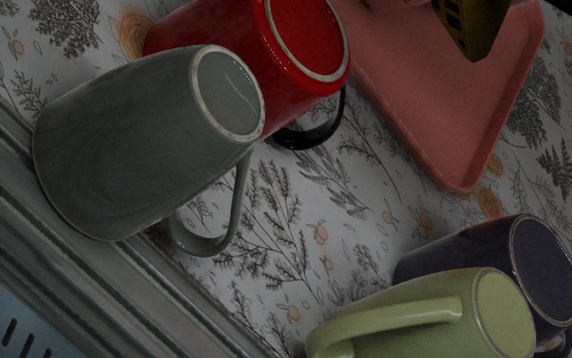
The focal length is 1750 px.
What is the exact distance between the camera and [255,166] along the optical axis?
3.377 ft

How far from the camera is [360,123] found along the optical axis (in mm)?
1132

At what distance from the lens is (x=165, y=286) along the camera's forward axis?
943 mm

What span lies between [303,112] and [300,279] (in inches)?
4.16

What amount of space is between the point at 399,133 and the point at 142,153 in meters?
0.332

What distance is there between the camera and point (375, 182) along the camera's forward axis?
3.673ft

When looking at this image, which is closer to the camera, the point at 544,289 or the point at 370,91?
the point at 544,289

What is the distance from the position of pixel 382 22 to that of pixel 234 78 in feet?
1.114

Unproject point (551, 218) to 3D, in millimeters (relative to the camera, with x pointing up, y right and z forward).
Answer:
(-29, 194, 1276)

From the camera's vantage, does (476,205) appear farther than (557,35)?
No

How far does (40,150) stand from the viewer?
886 mm

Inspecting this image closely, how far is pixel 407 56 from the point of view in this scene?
1204mm

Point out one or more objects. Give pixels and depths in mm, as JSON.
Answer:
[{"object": "gray mug", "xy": [167, 143], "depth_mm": 847}]

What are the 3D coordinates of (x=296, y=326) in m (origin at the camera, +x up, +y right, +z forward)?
(-0.084, 0.006, 1.001)

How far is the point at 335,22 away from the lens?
0.993m

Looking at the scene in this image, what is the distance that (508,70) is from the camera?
130.7 centimetres

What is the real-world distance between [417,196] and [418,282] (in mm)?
169

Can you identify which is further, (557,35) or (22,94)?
(557,35)
